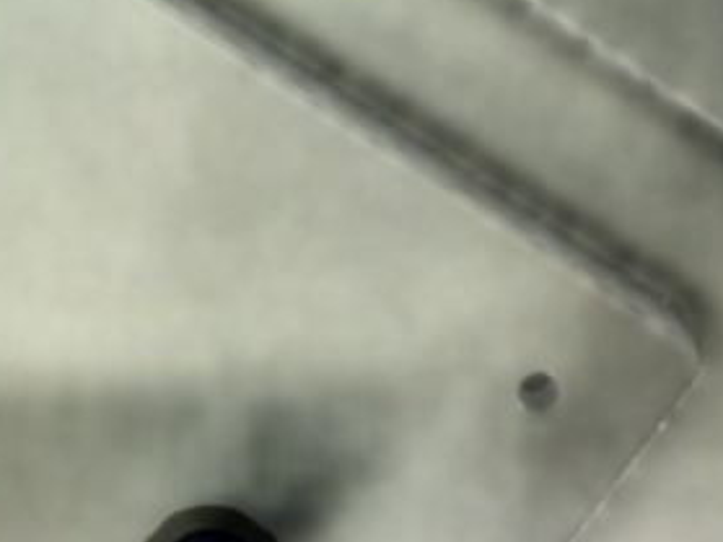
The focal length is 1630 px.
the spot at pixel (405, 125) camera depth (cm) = 13.7
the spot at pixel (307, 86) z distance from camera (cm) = 12.9
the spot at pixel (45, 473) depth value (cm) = 13.6
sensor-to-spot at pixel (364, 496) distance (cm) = 13.8
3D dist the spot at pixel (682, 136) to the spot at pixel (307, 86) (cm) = 3.3
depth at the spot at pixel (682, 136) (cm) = 13.9
